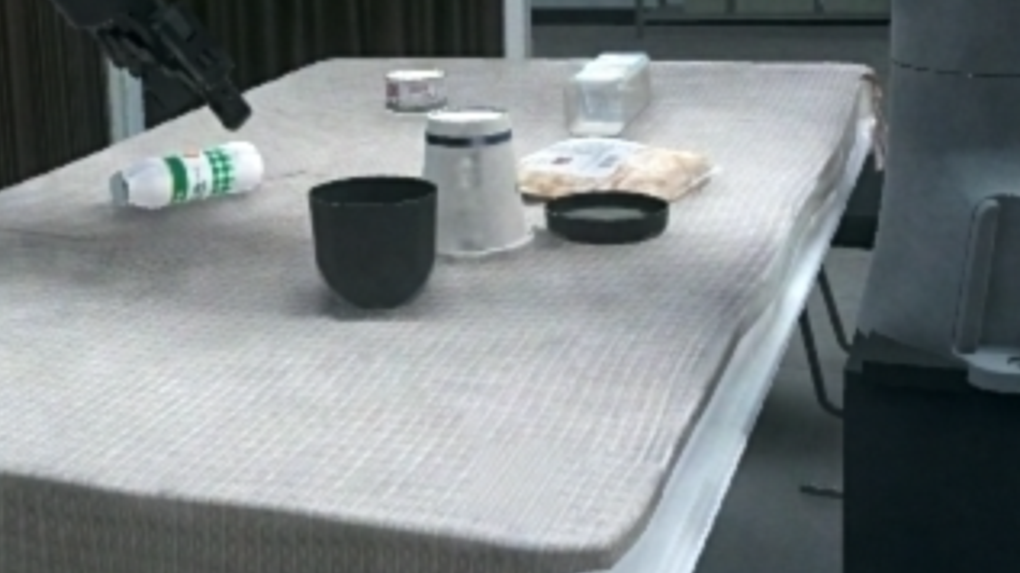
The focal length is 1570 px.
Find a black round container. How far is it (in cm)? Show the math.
Location: (394, 268)
Edges: (312, 243), (437, 243)
Span in pixels = 437 - 312 = 125 px
True span: about 7.2 cm
Distance from the camera = focal length * true span / span in pixels = 1570 * 7.2 / 125 = 90.4 cm
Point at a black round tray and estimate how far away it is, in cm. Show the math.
Location: (651, 210)
Edges: (543, 217), (669, 217)
Span in pixels = 669 - 543 = 126 px
True span: about 8.0 cm
Distance from the camera = focal length * true span / span in pixels = 1570 * 8.0 / 126 = 99.7 cm
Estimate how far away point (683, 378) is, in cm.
76.7
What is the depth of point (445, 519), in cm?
62.5
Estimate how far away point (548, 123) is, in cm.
142.3
